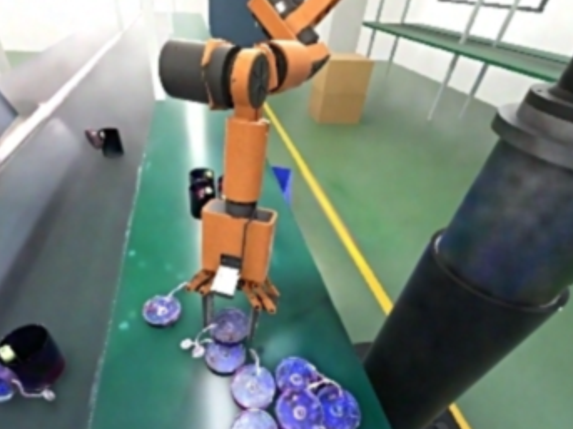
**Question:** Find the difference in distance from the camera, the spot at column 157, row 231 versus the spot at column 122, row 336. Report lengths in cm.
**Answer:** Approximately 21.7 cm.

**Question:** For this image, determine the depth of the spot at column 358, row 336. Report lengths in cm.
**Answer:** Approximately 144.1 cm.

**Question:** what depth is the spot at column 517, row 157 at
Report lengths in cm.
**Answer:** Approximately 33.4 cm.

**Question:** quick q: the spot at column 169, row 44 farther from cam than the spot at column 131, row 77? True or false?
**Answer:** False.

